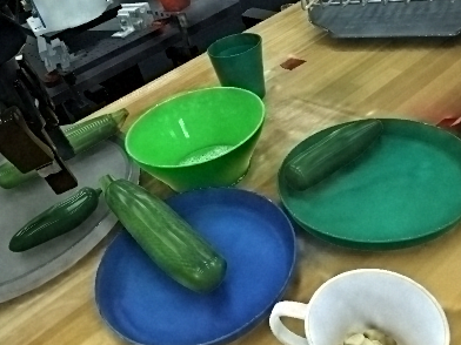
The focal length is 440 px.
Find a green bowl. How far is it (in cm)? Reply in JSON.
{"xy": [165, 136], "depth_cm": 53.7}
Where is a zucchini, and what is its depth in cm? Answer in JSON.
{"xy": [198, 271], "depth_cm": 34.8}
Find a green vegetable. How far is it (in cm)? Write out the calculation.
Pixel: (45, 223)
Edge pixels: (9, 249), (99, 195)
Apparent span = sqrt((99 - 9)**2 + (249 - 195)**2) = 105 px
Physical span ~ 10.9 cm
Distance from the camera = focal length * physical span / apparent span = 440 * 10.9 / 105 = 45.7 cm
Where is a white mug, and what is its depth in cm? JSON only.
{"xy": [371, 305], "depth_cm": 27.6}
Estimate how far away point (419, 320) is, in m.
0.255
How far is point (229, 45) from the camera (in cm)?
62.0
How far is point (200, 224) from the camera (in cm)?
44.5
